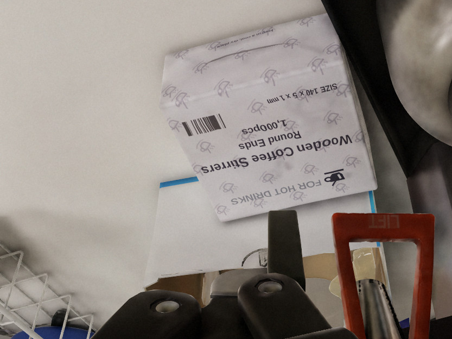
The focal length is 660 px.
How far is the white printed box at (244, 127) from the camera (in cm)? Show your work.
Actual size ≈ 14.6 cm
Edges: (180, 145), (358, 98)
Apparent size = √((358 - 180)² + (145 - 98)²) = 184 px
Depth = focal length × actual size / apparent size = 660 × 14.6 / 184 = 52.4 cm
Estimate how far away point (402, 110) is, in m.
0.574
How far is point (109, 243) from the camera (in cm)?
71.9
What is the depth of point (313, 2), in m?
0.513
